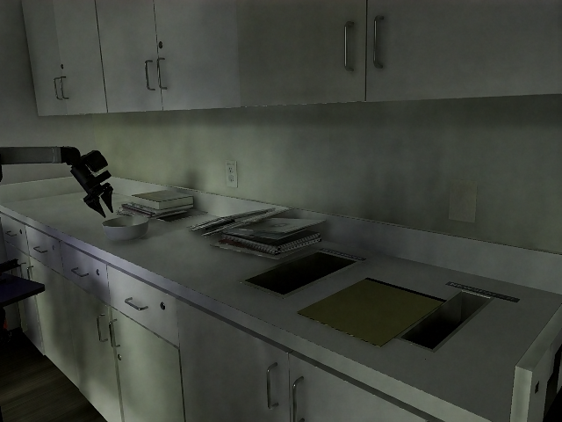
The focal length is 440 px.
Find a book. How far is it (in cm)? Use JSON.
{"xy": [168, 198], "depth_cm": 203.6}
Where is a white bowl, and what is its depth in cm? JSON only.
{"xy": [132, 224], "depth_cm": 175.5}
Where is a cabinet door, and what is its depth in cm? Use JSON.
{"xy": [147, 401], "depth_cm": 149.5}
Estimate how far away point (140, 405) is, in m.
1.544
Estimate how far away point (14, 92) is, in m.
2.458
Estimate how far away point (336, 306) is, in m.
1.043
